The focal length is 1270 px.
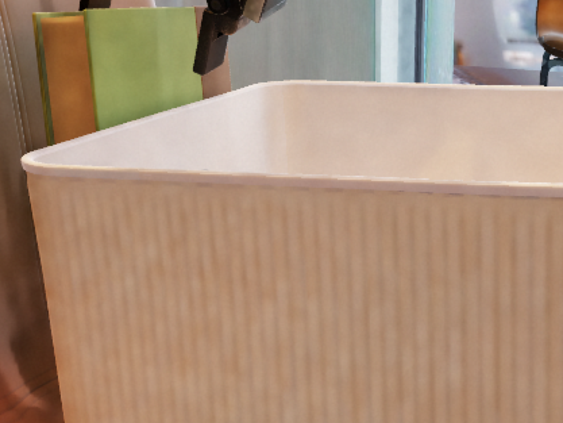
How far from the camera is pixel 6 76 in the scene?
667mm

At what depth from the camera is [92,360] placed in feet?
1.76

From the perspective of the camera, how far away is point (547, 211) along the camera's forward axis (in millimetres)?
445

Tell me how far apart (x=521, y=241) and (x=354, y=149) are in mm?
325

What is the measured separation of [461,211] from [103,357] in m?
0.17

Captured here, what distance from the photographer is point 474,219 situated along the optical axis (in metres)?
0.46

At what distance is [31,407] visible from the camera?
25.32 inches

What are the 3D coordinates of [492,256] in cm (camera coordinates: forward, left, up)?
(45.6, -7.6, -1.6)

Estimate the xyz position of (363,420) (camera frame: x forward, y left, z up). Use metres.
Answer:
(0.491, -0.032, -0.081)

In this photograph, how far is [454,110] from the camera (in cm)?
74.2

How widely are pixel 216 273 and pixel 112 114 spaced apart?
0.15 metres

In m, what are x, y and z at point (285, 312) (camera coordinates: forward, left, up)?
(0.493, -0.002, -0.039)

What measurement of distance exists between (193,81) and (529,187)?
11.55 inches

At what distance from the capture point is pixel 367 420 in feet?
1.61

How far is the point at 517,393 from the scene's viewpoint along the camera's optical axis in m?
0.47

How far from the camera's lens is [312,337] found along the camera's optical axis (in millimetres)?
490
